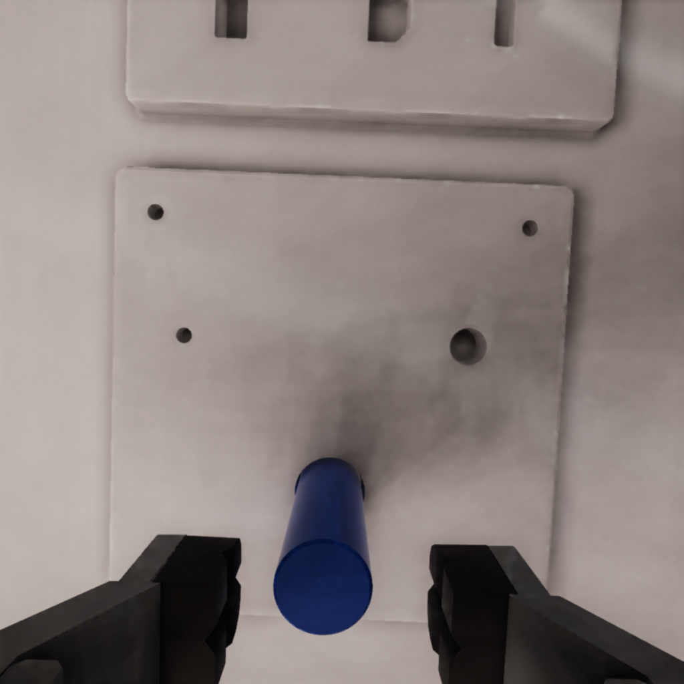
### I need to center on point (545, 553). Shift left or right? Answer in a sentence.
To reach point (545, 553), the hand has to go right.

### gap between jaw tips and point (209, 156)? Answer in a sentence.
From the end effector fingertips to point (209, 156) it is 4.0 in.

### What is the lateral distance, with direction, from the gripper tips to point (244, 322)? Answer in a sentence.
The horizontal offset in the image from the tool tip to point (244, 322) is 0.9 in left.

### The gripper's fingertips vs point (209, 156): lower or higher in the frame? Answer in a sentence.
The gripper's fingertips are lower in the frame.

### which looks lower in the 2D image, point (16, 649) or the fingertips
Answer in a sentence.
Point (16, 649) is lower in the 2D image.

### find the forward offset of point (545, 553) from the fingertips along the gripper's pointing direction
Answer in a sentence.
Along the gripper's pointing direction, point (545, 553) lies ahead of the fingertips by 1.1 in.

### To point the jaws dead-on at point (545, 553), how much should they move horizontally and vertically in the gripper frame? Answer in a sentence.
The sideways and vertical offset from the gripper's axis to point (545, 553) is 2.1 in right and 0.4 in down.

